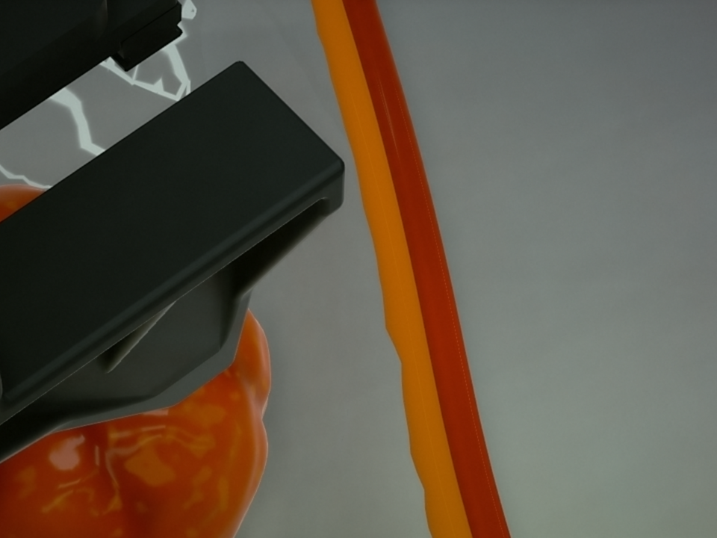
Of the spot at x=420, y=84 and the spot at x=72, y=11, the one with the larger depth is the spot at x=420, y=84.
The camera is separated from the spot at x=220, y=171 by 15.9 inches.
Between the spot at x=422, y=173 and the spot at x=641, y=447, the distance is 2.5 inches.
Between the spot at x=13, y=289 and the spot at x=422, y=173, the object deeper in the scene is the spot at x=422, y=173.
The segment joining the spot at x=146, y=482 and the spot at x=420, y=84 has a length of 5.1 inches.
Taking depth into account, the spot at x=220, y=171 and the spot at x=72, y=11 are 1.2 inches apart.
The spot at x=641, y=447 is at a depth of 22.8 inches.
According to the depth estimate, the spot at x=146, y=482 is 20.4 inches from the camera.
